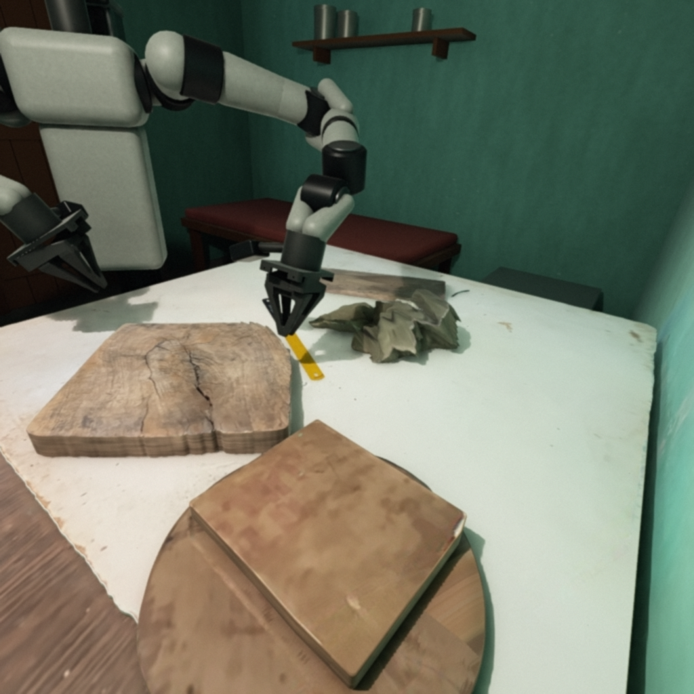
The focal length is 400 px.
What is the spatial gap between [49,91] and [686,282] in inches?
49.79

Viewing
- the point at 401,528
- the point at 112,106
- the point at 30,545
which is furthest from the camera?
the point at 112,106

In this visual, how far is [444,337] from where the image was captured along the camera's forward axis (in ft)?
2.121

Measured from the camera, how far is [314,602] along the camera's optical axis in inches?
10.83

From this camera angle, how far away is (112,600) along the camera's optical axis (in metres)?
0.315

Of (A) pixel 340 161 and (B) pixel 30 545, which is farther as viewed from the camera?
(A) pixel 340 161

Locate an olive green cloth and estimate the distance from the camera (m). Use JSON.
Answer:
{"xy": [394, 328], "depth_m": 0.623}

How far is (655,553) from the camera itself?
39.7 cm

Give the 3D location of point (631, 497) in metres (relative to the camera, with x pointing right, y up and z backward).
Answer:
(0.305, -0.161, -0.423)

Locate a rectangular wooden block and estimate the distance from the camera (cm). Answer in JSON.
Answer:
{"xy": [325, 566], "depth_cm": 29.8}

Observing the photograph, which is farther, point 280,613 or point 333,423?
point 333,423

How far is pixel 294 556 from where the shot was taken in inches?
11.98

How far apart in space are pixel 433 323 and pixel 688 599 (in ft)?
1.378

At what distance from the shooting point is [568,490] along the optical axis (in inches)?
16.82

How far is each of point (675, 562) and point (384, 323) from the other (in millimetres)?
425

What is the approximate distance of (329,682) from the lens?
0.825 ft

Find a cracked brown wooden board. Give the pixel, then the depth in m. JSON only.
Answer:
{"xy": [226, 411], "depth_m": 0.463}

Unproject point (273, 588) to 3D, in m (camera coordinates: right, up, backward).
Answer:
(-0.052, -0.172, -0.282)

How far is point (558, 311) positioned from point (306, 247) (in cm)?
62.3

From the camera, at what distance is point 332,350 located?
0.669 m
